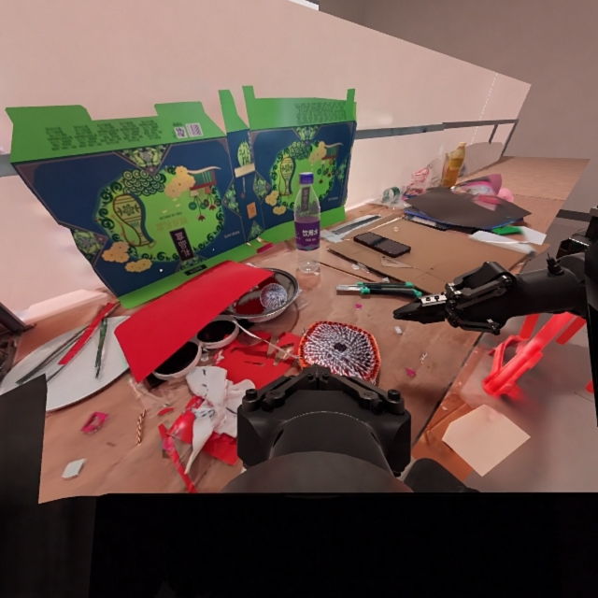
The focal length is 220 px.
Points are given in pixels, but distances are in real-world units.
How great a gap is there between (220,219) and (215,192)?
0.229 ft

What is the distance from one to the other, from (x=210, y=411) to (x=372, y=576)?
0.977 feet

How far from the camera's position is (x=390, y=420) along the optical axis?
0.107 metres

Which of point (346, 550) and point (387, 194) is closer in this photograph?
point (346, 550)

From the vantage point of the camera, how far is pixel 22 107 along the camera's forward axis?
319 millimetres

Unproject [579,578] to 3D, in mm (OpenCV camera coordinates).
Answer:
(16, 16, 12)

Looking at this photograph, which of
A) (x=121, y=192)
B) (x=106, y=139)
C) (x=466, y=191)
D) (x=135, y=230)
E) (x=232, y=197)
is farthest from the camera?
(x=466, y=191)

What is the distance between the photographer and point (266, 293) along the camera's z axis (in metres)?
0.418

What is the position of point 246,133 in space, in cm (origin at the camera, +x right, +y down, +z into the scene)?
(-13.1, -41.2, 54.1)

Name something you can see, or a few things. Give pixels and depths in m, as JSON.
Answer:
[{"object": "cardboard sheet", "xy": [432, 248], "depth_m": 0.642}, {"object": "white round plate", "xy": [80, 377], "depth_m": 0.341}, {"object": "red card sheet", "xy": [190, 313], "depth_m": 0.403}, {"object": "green blue box", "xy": [177, 200], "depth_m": 0.502}]

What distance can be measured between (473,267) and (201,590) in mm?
706

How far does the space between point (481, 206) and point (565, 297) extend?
0.827 metres

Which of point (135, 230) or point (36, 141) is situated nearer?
point (36, 141)

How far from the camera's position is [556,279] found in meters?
0.229

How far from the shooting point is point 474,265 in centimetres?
55.8

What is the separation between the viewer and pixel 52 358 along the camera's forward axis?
37.1 centimetres

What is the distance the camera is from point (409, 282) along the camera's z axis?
1.590 feet

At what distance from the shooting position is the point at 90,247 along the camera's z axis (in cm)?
44.0
